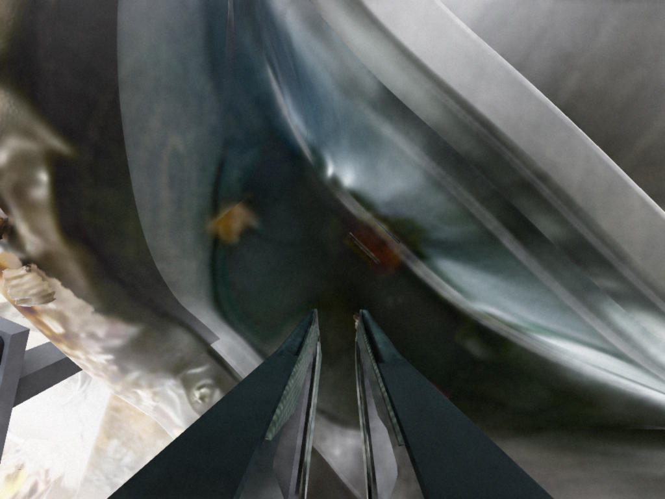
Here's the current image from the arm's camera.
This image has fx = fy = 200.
Measure the sideways offset of the point at (25, 1) from the jaws. (in centimeters) No need to be exact.
=> 9 left
From the wrist camera's point of view, how high or low is the point at (25, 1) relative to the gripper's aim? (in centimeters) No need to be exact.
=> 11 up
What advance is still needed to bring the fingertips level with the point at (131, 119)? (in centimeters) No need to be exact. Leave out the unit.
=> 2
the point at (52, 5) relative to the jaws, all three axes please
(in centimeters) No need to be exact.
=> 8 left / 11 up / 1 forward
Tell me how to nudge the arm so it's aiming right at the point at (131, 119). (in centimeters) No need to be exact.
=> 8 left / 8 up
Tell me how far into the scene the point at (25, 1) sits, measured from the camera. (in centimeters) No need to be exact. Leave out the unit.
=> 5
